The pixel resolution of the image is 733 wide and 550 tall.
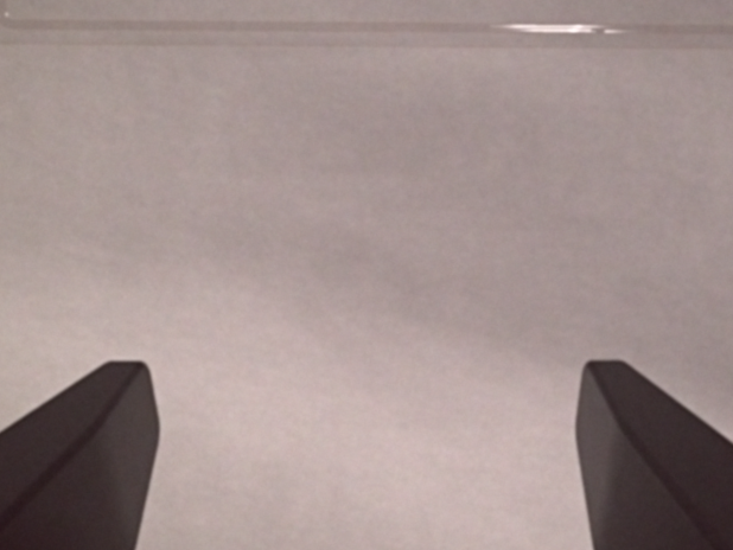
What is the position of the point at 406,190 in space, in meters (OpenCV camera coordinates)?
(0.008, -0.018, 0.169)

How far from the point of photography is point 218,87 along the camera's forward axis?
166mm

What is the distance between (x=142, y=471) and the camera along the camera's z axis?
85 mm

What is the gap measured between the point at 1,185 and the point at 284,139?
5.9cm

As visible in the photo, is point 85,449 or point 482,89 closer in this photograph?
point 85,449

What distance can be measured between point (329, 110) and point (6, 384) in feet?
0.297

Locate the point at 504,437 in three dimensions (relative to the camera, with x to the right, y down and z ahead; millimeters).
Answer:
(30, 36, 178)

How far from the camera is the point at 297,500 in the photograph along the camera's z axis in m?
0.181

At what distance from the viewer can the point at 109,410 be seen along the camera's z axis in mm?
76

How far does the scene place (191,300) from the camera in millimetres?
174

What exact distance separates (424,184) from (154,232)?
2.23 inches

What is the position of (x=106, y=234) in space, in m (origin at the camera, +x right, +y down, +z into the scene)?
(-0.054, -0.008, 0.172)

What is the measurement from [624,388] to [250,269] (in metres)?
0.108

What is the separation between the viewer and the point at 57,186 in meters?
0.170

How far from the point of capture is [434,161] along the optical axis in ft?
0.551

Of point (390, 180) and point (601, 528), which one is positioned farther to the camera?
point (390, 180)

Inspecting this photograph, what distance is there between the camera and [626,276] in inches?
6.75

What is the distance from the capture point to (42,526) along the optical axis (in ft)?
0.212

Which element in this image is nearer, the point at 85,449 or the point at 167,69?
the point at 85,449

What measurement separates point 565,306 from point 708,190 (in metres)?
0.038

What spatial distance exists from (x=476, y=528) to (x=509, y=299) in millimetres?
53
